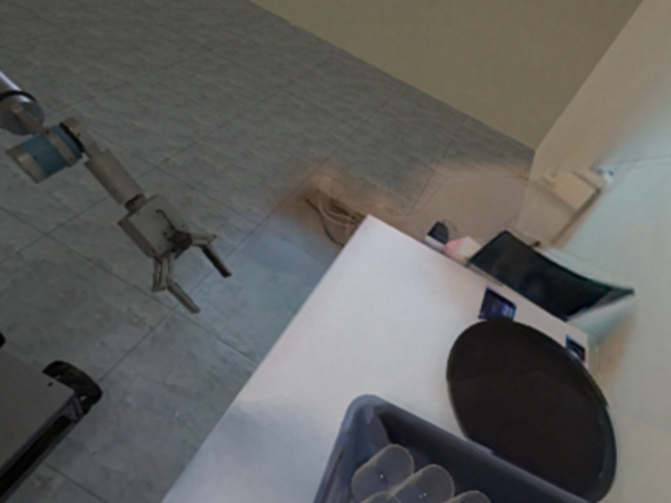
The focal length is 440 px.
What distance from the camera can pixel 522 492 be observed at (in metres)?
0.649

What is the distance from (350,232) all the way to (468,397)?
148.5cm

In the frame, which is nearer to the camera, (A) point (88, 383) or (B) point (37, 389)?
(B) point (37, 389)

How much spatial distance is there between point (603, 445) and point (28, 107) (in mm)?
1216

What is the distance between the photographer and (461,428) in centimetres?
79.0

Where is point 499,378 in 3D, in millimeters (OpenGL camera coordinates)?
(349, -268, -902)

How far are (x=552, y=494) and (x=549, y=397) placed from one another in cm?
30.8

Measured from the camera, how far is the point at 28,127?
0.722 metres

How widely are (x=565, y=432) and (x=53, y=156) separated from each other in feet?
3.397

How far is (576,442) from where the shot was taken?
2.786 feet

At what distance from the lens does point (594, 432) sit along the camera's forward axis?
0.874 metres

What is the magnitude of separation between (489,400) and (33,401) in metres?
1.092

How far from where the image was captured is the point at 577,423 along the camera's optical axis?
0.878 metres

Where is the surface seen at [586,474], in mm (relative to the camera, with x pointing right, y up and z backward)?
(485, -426, -809)

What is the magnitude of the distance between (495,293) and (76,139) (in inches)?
36.40

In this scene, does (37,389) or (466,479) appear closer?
(466,479)

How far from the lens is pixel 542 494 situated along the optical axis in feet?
2.094

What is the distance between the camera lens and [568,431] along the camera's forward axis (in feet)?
2.824

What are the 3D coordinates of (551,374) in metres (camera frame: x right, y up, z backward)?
(0.486, -0.273, -0.946)

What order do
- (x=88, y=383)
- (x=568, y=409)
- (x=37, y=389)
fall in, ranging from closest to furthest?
(x=568, y=409) → (x=37, y=389) → (x=88, y=383)

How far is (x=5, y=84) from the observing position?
72.9 cm

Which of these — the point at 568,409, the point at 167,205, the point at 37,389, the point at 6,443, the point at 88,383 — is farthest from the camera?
the point at 88,383

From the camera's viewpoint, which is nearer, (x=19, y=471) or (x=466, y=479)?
(x=466, y=479)
